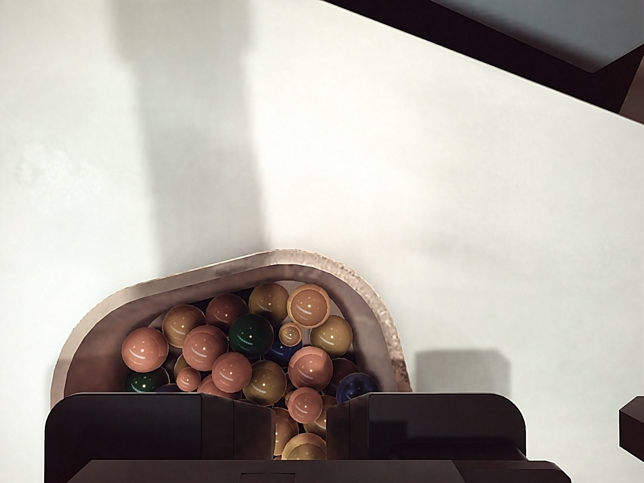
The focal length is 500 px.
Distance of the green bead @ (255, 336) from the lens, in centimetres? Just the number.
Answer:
18.7
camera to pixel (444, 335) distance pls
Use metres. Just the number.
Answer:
0.222
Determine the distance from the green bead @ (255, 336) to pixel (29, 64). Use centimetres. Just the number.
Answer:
15.7
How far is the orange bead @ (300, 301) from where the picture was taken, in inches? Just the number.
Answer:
7.6
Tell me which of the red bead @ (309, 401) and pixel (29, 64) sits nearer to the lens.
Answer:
red bead @ (309, 401)
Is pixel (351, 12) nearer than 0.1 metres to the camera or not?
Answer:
no
